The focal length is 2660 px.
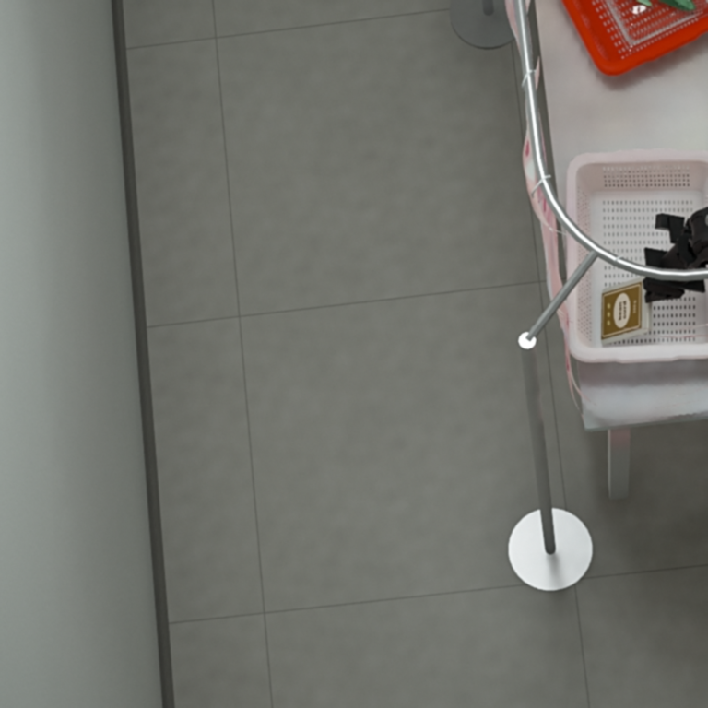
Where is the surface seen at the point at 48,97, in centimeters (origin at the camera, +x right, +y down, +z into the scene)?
(-52.0, -43.7, 452.1)

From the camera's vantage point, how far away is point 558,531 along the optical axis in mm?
5104

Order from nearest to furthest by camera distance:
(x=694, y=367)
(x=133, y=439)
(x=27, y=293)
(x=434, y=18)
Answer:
1. (x=27, y=293)
2. (x=694, y=367)
3. (x=133, y=439)
4. (x=434, y=18)

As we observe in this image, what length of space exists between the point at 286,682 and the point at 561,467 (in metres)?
0.674

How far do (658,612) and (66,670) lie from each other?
55.37 inches

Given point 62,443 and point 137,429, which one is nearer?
point 62,443

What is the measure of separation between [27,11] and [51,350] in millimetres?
582

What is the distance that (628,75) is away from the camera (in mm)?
4564

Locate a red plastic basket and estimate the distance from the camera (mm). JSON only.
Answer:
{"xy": [612, 65], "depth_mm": 4459}

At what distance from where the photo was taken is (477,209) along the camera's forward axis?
17.400 feet

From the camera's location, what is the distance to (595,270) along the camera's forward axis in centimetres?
447.2

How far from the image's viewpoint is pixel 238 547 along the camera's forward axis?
5166 mm

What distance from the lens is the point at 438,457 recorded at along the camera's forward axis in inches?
203.79

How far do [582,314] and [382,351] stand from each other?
0.917 m

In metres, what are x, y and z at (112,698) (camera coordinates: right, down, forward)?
(-0.406, 0.580, 4.478)

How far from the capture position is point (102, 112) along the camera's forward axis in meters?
5.123

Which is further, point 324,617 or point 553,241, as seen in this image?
point 324,617

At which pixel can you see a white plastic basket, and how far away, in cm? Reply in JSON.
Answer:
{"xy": [583, 170], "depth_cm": 442.8}

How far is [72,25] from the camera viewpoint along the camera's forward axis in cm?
487.1
